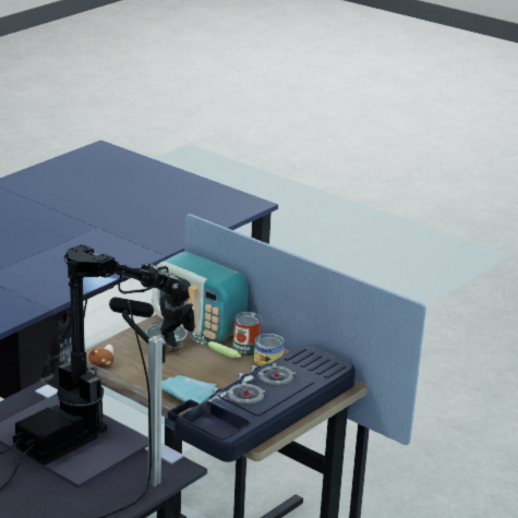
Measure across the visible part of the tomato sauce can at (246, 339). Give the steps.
Physical size ≈ 10.6 cm
Edges: (245, 355), (248, 312)
Size in pixels = sqrt((248 - 245)^2 + (355 - 312)^2) = 43 px
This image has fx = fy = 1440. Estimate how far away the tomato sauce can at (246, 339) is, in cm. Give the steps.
Depth = focal length * physical size / size in pixels = 1440 * 10.6 / 43 = 355.0 cm
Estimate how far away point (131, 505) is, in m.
2.96
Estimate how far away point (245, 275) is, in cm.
350.7
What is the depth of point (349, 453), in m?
4.33
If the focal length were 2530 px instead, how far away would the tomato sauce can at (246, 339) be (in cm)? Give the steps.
Depth = focal length * physical size / size in pixels = 2530 * 10.6 / 43 = 623.7 cm
